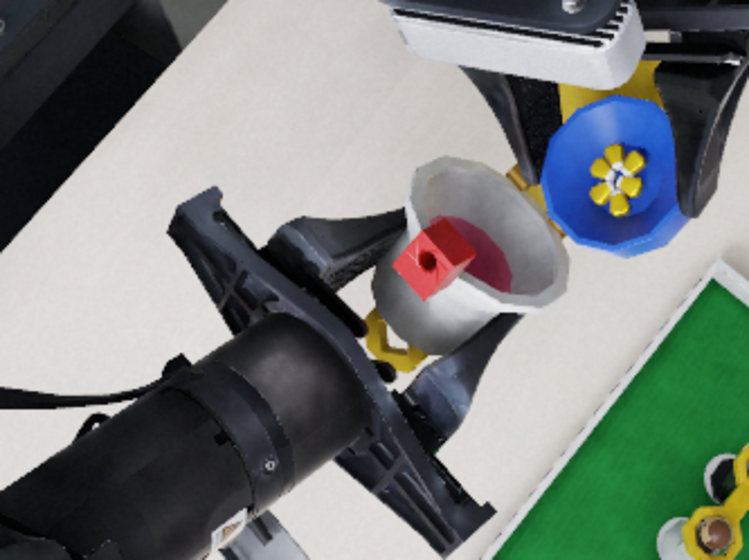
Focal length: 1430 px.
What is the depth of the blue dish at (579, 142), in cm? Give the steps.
Physical size ≈ 6.0 cm
Edge pixels: (594, 101), (626, 258)
Apparent size = √((626 − 594)² + (258 − 101)²) = 160 px
Depth = focal length × physical size / apparent size = 1430 × 6.0 / 160 = 53.6 cm
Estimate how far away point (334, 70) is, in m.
0.856
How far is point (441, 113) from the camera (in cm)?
85.8
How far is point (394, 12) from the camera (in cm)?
41.9
